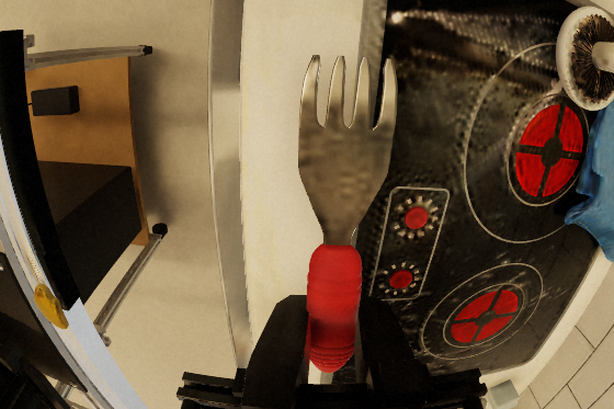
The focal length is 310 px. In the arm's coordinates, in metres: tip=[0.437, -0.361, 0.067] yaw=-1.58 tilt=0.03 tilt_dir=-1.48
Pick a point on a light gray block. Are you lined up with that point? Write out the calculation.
Light gray block: pixel (508, 393)
Where the gripper would land: (326, 261)
Gap right in the image ≈ 0.172 m
Gap up in the image ≈ -0.169 m
Image right, in the arm's axes = (cos(yaw), sin(yaw)) = (cos(-1.58), sin(-1.58)) = (-0.009, -1.000)
Image up, in the arm's axes = (-sin(yaw), cos(yaw)) = (1.000, -0.009)
Move = gap right × image right + gap up × image up = 0.172 × (-0.009, -1.000) + (-0.169) × (1.000, -0.009) = (-0.171, -0.170) m
Target = tip + move = (0.437, -0.361) + (-0.171, -0.170) = (0.266, -0.531) m
Length of the move = √((-0.171)² + (-0.170)²) = 0.241 m
Lined up (within 0.02 m)? 0.241 ≥ 0.02, so no
